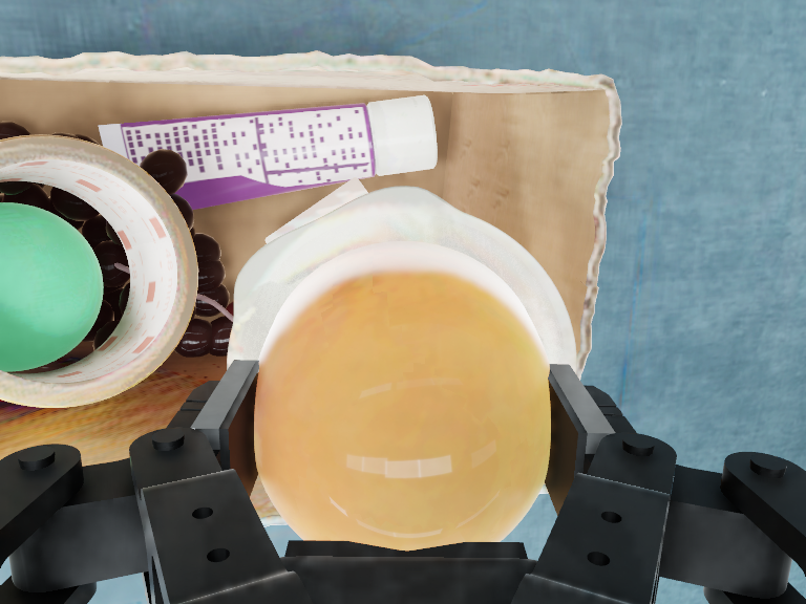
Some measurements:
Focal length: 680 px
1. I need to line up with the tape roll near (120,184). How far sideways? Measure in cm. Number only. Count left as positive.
9.8
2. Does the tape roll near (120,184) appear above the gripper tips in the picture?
yes
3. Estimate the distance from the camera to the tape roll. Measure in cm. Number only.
24.0
